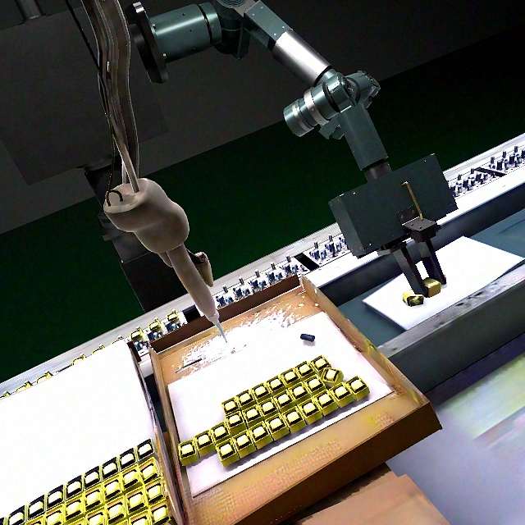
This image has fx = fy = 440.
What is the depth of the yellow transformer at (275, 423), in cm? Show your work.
Real size: about 2.7 cm
Edges: (271, 416), (282, 436)
Apparent size = sqrt((282 - 271)^2 + (436 - 416)^2) = 23 px
Depth = focal length * real size / apparent size = 440 * 2.7 / 23 = 51.7 cm
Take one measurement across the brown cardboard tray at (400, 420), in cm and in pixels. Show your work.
Real size: about 29.6 cm
Edges: (172, 453), (379, 350)
Apparent size = sqrt((379 - 172)^2 + (453 - 350)^2) = 231 px
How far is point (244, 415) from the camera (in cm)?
54.0
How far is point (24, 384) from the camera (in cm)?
76.2
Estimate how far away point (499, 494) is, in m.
0.525
